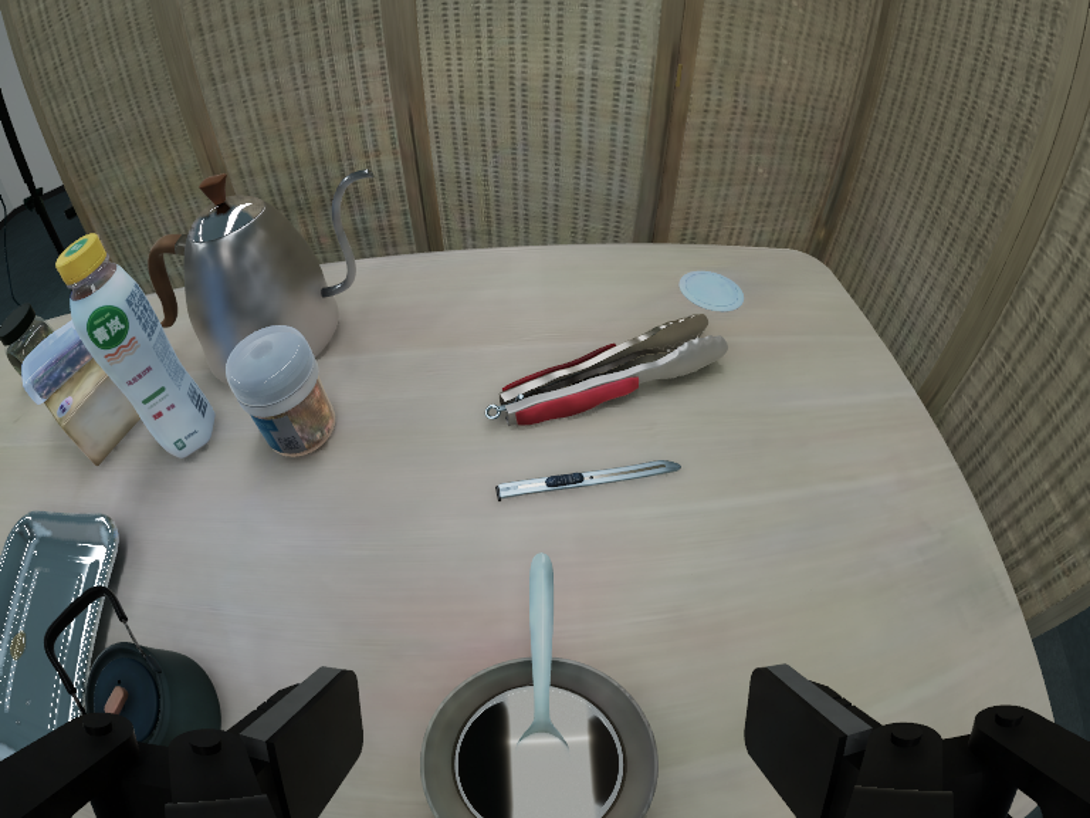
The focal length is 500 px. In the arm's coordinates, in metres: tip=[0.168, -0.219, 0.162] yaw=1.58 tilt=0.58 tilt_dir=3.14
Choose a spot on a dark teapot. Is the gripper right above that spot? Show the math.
Dark teapot: at (185, 702)
Spot straight below the gripper: (545, 740)
Offset right in the picture ~ -0.222 m
Offset up in the picture ~ -0.011 m, after correcting for the viewing angle (in raw pixels, the point is above the landing spot)
Picture right, in the arm's axes = (cos(yaw), sin(yaw)) = (cos(1.58), sin(1.58)) = (-0.009, 1.000)
Picture up, in the arm's axes = (-sin(yaw), cos(yaw)) = (-1.000, -0.009)
Move = offset right * picture right + offset up * picture up = -0.222 * (-0.009, 1.000) + (-0.011) * (-1.000, -0.009) = (0.013, -0.222) m
Goal = tip + move = (0.168, -0.219) + (0.013, -0.222) = (0.181, -0.441) m
Distance to move = sqrt(0.013**2 + (-0.222)**2) = 0.222 m
Lined up (within 0.02 m)? 0.222 >= 0.02, so no
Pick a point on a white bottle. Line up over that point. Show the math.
White bottle: at (149, 369)
Spot straight below the gripper: (545, 740)
Offset right in the picture ~ -0.314 m
Offset up in the picture ~ 0.211 m
Picture right, in the arm's axes = (cos(yaw), sin(yaw)) = (cos(1.58), sin(1.58)) = (-0.009, 1.000)
Picture up, in the arm's axes = (-sin(yaw), cos(yaw)) = (-1.000, -0.009)
Move = offset right * picture right + offset up * picture up = -0.314 * (-0.009, 1.000) + 0.211 * (-1.000, -0.009) = (-0.208, -0.316) m
Goal = tip + move = (0.168, -0.219) + (-0.208, -0.316) = (-0.040, -0.535) m
Distance to move = sqrt((-0.208)**2 + (-0.316)**2) = 0.378 m
Lined up to begin with (within 0.02 m)? 0.378 >= 0.02, so no
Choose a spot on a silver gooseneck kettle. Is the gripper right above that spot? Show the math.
Silver gooseneck kettle: at (274, 264)
Spot straight below the gripper: (545, 740)
Offset right in the picture ~ -0.238 m
Offset up in the picture ~ 0.331 m
Picture right, in the arm's axes = (cos(yaw), sin(yaw)) = (cos(1.58), sin(1.58)) = (-0.009, 1.000)
Picture up, in the arm's axes = (-sin(yaw), cos(yaw)) = (-1.000, -0.009)
Move = offset right * picture right + offset up * picture up = -0.238 * (-0.009, 1.000) + 0.331 * (-1.000, -0.009) = (-0.329, -0.241) m
Goal = tip + move = (0.168, -0.219) + (-0.329, -0.241) = (-0.161, -0.460) m
Distance to move = sqrt((-0.329)**2 + (-0.241)**2) = 0.408 m
Lined up (within 0.02 m)? 0.408 >= 0.02, so no
